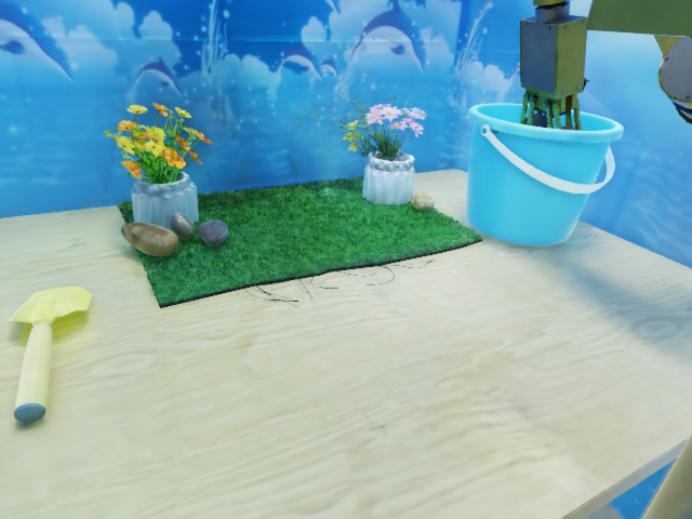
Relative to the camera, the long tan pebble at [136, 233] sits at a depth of 58 cm.
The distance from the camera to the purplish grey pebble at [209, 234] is 62 cm.
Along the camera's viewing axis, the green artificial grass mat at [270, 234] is 68 cm out.
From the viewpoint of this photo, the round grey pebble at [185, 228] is 62 cm away.
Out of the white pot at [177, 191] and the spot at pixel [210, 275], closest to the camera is the spot at pixel [210, 275].
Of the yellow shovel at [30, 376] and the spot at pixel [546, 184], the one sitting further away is the spot at pixel [546, 184].
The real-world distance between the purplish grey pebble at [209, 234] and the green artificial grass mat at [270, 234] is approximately 9 cm.
